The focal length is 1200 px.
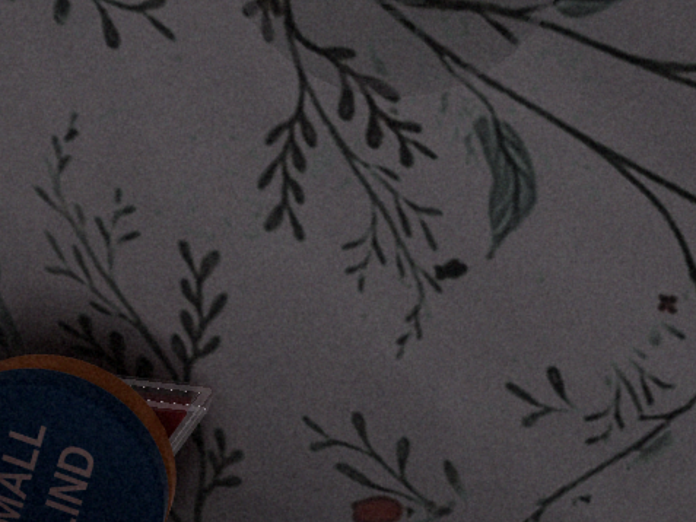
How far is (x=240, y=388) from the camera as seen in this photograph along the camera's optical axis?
0.791 feet

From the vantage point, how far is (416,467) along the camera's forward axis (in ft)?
0.81

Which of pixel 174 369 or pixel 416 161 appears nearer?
pixel 416 161

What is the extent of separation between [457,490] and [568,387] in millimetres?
32

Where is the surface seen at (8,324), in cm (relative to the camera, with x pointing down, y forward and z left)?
(1.3, 23.9, 6.8)

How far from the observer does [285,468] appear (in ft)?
0.81

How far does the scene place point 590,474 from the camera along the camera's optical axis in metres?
0.24

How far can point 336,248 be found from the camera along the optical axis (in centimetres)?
22.8

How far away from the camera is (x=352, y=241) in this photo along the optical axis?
0.23 m

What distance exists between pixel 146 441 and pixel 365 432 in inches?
1.74

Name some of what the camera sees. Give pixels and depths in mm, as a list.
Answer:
- orange big blind button [116, 391]: 228 mm
- blue small blind button [34, 492]: 230 mm

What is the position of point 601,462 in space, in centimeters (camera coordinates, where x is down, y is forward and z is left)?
(3.9, 24.2, -4.9)

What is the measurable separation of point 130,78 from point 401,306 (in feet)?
0.22

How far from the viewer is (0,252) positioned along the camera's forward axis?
233mm

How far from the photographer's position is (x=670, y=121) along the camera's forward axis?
0.21m

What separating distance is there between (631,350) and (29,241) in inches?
4.60
